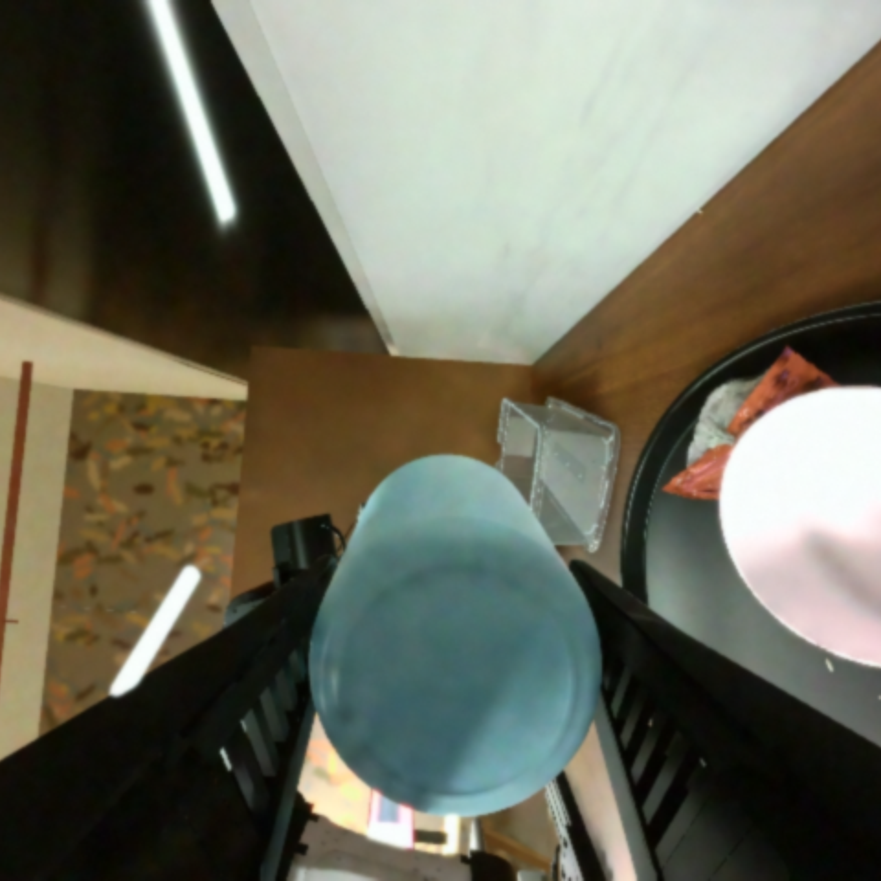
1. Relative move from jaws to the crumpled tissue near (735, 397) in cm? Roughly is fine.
20 centimeters to the right, then 0 centimeters up, then 17 centimeters forward
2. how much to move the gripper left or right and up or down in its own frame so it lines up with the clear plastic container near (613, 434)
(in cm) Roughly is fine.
22 centimeters to the right, then 10 centimeters down
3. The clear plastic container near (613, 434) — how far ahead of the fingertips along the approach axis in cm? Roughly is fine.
35 centimeters
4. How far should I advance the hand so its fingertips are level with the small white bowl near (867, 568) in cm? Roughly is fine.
7 centimeters
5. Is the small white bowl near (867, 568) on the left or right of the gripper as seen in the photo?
Right
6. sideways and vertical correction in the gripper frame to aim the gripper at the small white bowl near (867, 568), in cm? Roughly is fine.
22 centimeters to the right, then 6 centimeters down
